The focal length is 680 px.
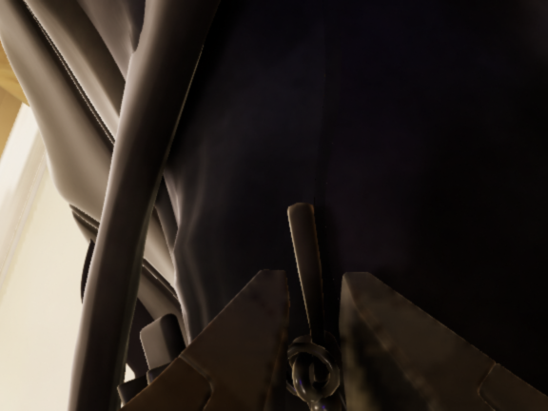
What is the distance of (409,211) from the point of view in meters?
0.129

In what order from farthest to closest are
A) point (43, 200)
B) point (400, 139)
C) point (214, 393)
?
point (43, 200), point (400, 139), point (214, 393)

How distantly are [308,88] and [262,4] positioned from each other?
0.026 metres

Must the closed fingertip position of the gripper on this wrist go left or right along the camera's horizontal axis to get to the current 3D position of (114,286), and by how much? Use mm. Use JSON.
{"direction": "left", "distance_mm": 46}

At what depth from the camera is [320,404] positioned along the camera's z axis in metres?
0.109

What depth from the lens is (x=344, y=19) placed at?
0.486 feet

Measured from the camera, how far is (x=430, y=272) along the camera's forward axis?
123 mm

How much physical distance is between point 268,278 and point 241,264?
0.032m

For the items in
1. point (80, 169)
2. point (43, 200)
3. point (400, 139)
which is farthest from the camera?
point (43, 200)

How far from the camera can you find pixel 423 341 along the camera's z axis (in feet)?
0.264

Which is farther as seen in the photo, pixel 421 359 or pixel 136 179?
pixel 136 179

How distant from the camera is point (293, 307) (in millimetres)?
125

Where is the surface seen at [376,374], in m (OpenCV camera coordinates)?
(0.013, 0.021, 0.084)

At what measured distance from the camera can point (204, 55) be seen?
162mm

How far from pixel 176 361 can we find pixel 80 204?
0.304 m

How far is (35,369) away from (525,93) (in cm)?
72.0

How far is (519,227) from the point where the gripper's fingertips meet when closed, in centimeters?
4.6

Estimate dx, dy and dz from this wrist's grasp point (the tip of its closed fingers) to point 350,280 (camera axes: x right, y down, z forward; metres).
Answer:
(0.006, -0.004, -0.008)

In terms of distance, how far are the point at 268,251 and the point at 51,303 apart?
0.708 m

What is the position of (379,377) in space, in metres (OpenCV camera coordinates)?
(0.013, 0.021, 0.083)

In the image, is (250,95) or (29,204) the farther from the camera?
(29,204)

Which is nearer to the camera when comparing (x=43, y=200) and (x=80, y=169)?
(x=80, y=169)

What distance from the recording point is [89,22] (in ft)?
0.677

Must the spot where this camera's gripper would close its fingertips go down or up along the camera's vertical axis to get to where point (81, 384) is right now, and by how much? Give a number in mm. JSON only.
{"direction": "down", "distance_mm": 32}

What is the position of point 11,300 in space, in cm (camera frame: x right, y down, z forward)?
(-31.5, 11.4, 81.6)

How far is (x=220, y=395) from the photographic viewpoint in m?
0.066

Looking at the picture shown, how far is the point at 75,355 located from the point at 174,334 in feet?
0.176
